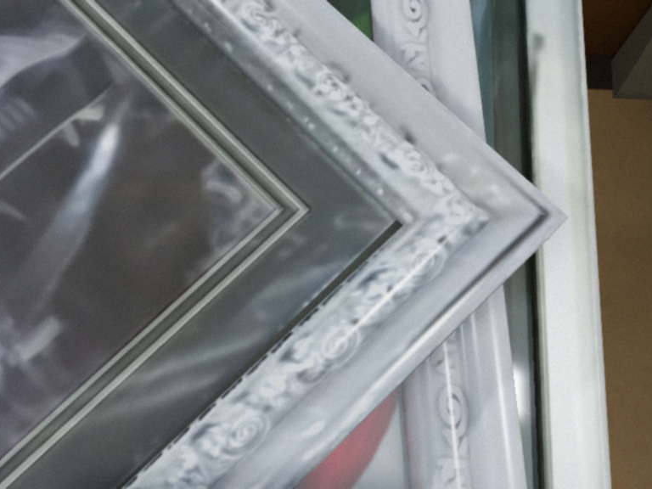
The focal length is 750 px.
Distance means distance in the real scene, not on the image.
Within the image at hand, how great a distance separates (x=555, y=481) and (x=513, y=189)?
0.085 meters

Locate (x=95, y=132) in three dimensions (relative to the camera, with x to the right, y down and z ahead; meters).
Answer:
(-0.067, -0.033, 0.215)

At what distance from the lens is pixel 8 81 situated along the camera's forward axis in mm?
220

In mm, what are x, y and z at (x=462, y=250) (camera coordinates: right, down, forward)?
(35, 1, 195)

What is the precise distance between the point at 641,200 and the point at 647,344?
10.26 inches

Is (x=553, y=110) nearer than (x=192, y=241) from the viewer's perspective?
No

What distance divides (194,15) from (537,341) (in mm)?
142

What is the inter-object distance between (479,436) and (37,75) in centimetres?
16.4

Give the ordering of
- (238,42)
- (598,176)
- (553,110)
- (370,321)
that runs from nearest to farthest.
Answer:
(370,321), (238,42), (553,110), (598,176)

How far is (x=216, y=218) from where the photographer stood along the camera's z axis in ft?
0.678

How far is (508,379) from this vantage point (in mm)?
203

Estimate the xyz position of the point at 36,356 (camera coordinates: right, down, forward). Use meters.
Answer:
(-0.077, 0.030, 0.196)

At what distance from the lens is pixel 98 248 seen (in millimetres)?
204

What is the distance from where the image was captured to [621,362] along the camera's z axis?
4.234ft

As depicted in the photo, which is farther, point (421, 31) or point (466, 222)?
point (421, 31)

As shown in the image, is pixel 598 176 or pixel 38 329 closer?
pixel 38 329

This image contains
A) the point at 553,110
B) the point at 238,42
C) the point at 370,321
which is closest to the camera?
the point at 370,321

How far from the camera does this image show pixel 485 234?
196 mm

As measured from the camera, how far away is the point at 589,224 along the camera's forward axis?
233mm

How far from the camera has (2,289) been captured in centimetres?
20.1

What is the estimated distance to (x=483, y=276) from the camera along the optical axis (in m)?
0.189

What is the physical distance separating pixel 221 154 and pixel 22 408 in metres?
0.086

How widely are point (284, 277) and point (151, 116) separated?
0.205ft
